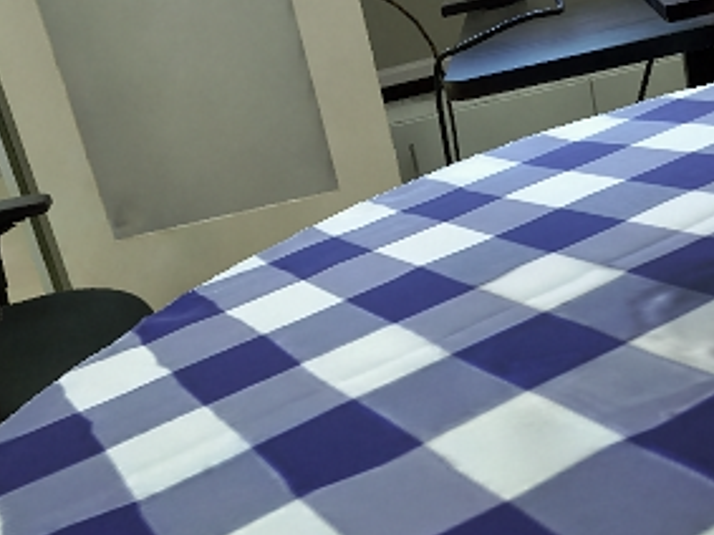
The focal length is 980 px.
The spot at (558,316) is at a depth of 359 mm.
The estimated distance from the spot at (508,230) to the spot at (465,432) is 180 mm.
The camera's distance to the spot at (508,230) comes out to 460 mm.
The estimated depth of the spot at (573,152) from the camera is 558 mm.
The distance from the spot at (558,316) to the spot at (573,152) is 220 mm.
